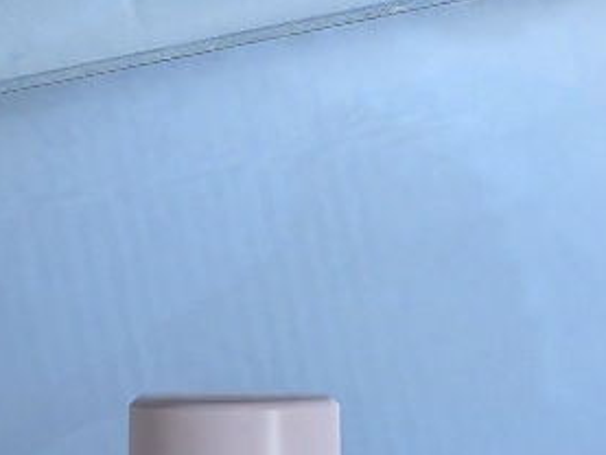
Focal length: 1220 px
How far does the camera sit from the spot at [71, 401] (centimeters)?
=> approximately 21.4 cm
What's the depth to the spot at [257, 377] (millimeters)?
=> approximately 217 mm
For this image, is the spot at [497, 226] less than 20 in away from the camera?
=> yes
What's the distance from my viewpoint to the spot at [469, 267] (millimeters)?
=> approximately 222 mm
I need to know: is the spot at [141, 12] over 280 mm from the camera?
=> no
